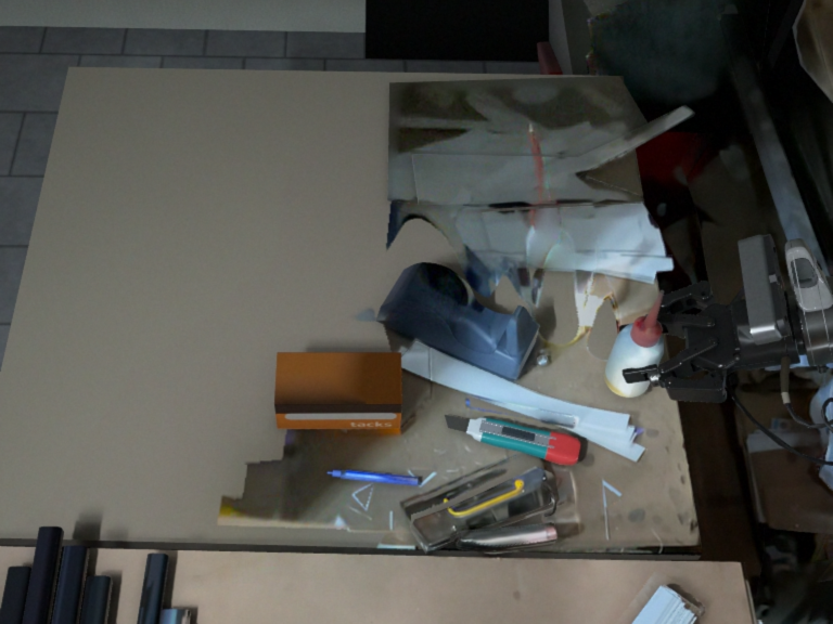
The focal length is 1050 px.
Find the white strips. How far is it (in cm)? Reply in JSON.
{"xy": [609, 430], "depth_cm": 116.9}
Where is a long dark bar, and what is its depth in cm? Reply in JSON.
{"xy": [155, 571], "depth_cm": 99.4}
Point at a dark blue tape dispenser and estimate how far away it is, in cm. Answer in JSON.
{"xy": [435, 311], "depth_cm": 116.7}
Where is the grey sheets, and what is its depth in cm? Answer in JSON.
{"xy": [439, 113], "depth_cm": 142.8}
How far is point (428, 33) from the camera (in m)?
2.572
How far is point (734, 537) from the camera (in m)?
1.724
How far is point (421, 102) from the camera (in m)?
1.438
